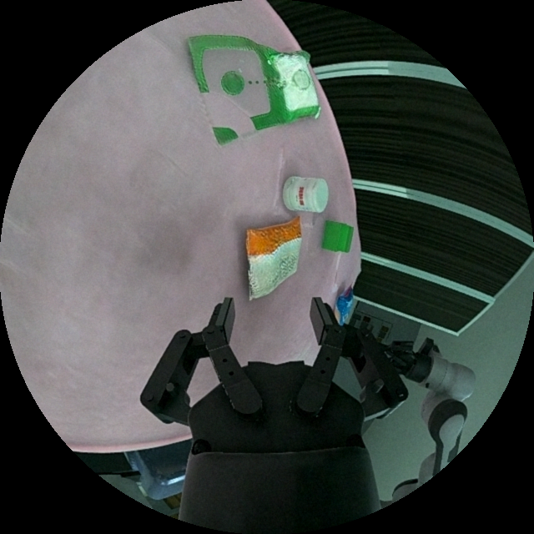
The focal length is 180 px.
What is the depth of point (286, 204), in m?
0.257
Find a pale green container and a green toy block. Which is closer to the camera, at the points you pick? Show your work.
Pale green container: at (293, 188), depth ≈ 23.9 cm
Green toy block: at (334, 242), depth ≈ 38.8 cm
Compare the depths: 23.9 < 38.8
Closer to the camera: pale green container
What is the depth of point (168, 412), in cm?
6.2
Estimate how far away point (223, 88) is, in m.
0.125
